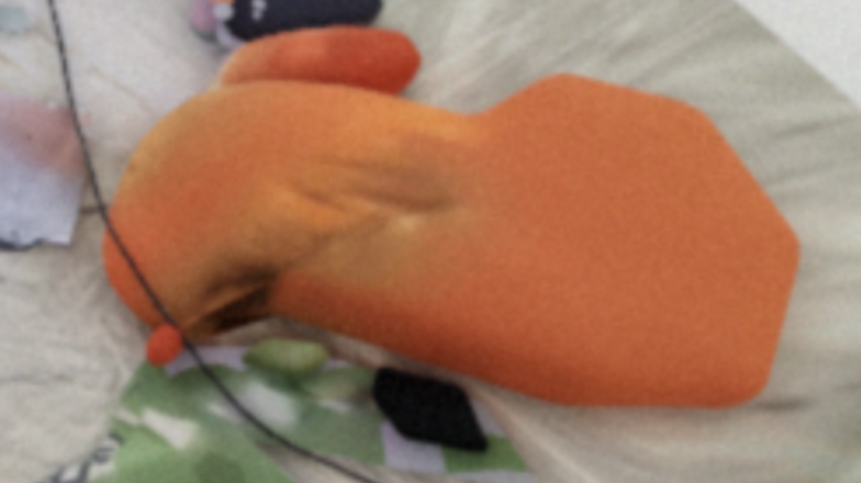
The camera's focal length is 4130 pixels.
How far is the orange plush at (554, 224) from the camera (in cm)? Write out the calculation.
Physical size ≈ 54.9 cm
Opposite edges: (119, 183), (801, 248)
Apparent size = √((801 - 119)² + (248 - 183)²) = 685 px
Distance = focal length · physical size / apparent size = 4130 · 54.9 / 685 = 331.0 cm
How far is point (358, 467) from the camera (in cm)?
322.8
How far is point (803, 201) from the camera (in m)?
3.41
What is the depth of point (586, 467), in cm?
325.0
